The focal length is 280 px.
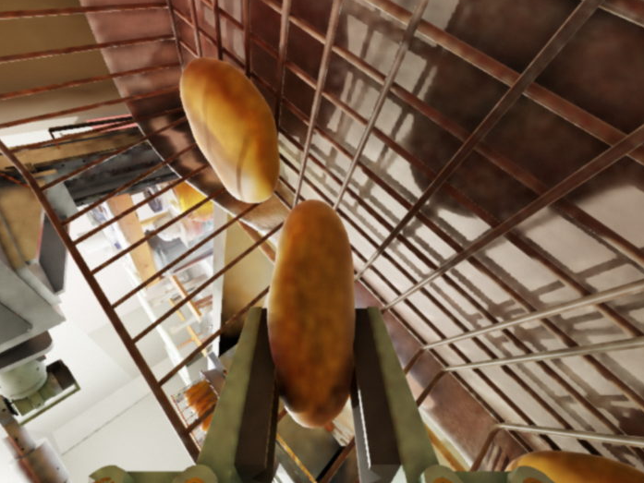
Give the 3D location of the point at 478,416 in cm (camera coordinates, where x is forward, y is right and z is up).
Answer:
(18.8, 10.3, -11.7)

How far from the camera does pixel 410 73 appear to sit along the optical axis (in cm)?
11.8

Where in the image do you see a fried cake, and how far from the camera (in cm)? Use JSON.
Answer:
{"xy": [322, 352], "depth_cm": 8.0}

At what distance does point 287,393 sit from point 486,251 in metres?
0.110

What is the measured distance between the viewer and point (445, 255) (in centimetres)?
15.2

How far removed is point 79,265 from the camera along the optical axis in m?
0.173

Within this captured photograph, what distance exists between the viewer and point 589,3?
0.060 m

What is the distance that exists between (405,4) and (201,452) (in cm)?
15.9

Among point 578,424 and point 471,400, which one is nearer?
point 578,424

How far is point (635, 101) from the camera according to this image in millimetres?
80

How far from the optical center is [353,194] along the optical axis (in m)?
0.148

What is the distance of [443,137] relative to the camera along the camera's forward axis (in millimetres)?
121

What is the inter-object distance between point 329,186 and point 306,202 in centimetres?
9.3

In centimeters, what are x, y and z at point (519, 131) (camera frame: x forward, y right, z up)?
(10.1, 6.9, 3.9)

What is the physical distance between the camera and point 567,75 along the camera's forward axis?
0.283 feet

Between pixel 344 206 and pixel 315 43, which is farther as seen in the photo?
pixel 344 206

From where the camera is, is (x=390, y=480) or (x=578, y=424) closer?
(x=390, y=480)

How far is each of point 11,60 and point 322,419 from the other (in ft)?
0.841
